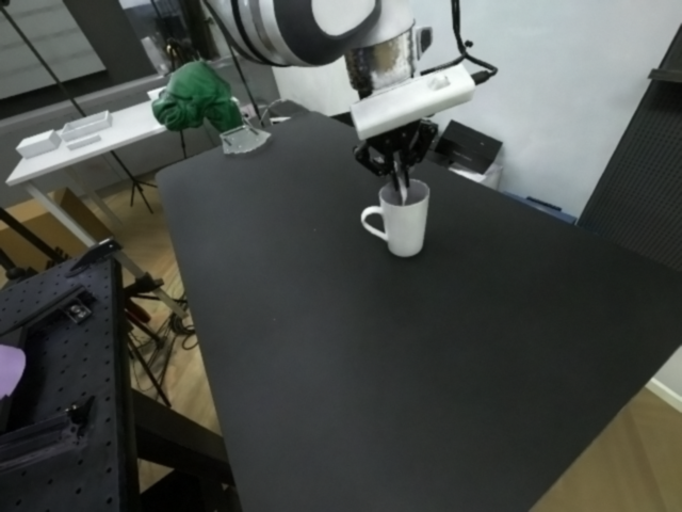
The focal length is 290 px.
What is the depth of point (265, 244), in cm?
66.4
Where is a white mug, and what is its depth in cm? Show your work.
Location: (407, 224)
Opposite edges: (362, 212), (426, 220)
Size in pixels = √((426 − 362)² + (220 − 212)²) = 64 px
Real size ≈ 11.3 cm
Depth = focal length × real size / size in pixels = 290 × 11.3 / 64 = 51.2 cm
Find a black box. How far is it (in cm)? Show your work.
Location: (473, 144)
Opposite edges: (442, 135), (494, 159)
Size in pixels = √((494 − 442)² + (159 − 135)²) = 57 px
Real size ≈ 20.0 cm
Depth = focal length × real size / size in pixels = 290 × 20.0 / 57 = 101.8 cm
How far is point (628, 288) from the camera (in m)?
0.439
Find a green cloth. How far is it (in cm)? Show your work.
Location: (209, 100)
Opposite edges: (154, 116), (231, 88)
Size in pixels = √((231 − 154)² + (116 − 88)²) = 82 px
Real size ≈ 46.1 cm
Depth = focal length × real size / size in pixels = 290 × 46.1 / 82 = 163.0 cm
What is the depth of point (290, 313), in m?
0.516
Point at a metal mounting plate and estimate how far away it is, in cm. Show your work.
Location: (256, 142)
Opposite edges: (223, 148), (268, 133)
Size in pixels = √((268 − 223)² + (148 − 133)²) = 47 px
Real size ≈ 17.6 cm
Depth = focal length × real size / size in pixels = 290 × 17.6 / 47 = 108.6 cm
